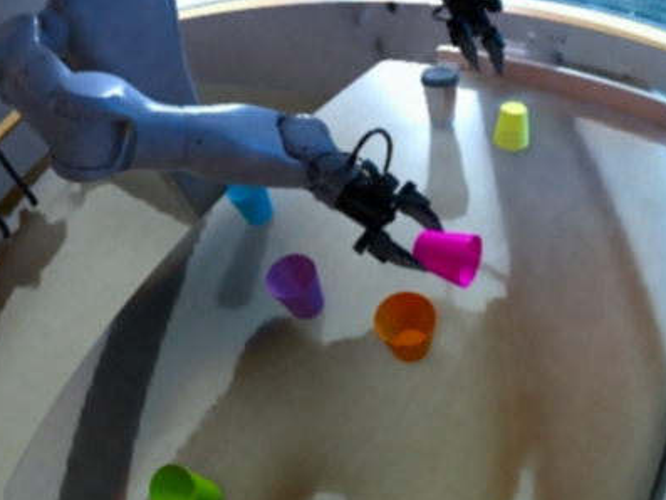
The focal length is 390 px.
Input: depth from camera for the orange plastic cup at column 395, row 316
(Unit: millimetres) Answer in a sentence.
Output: I'd say 511 millimeters.
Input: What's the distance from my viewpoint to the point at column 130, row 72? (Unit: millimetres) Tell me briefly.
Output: Close to 577 millimeters.
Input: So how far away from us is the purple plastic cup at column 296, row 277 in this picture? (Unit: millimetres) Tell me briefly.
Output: Looks like 601 millimeters.
